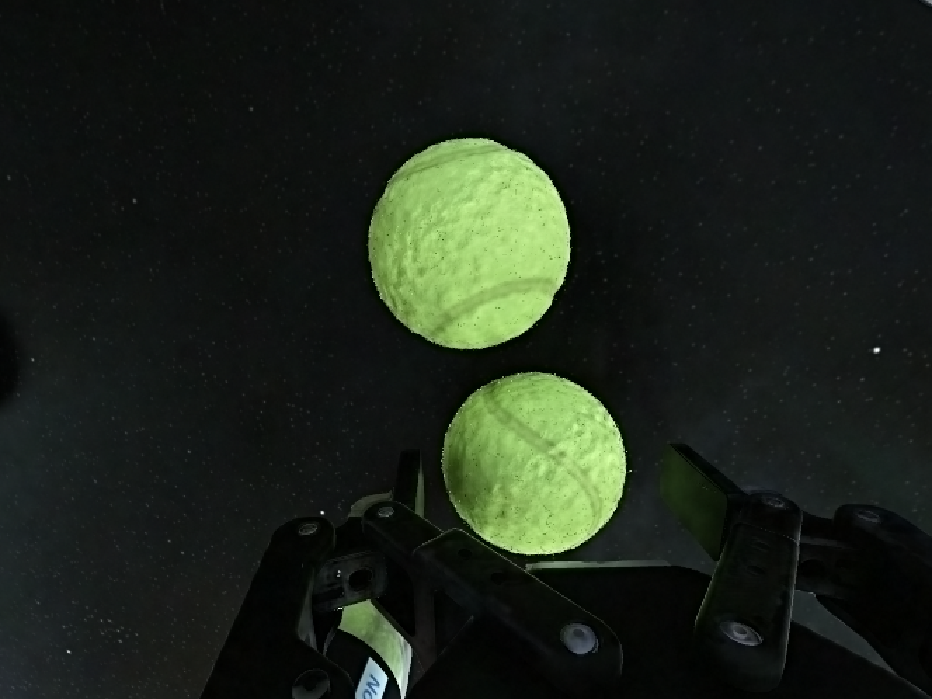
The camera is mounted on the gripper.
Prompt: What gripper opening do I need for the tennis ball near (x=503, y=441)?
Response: Roughly 6.4 centimeters.

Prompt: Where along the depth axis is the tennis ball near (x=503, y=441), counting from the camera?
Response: Roughly 14.2 centimeters.

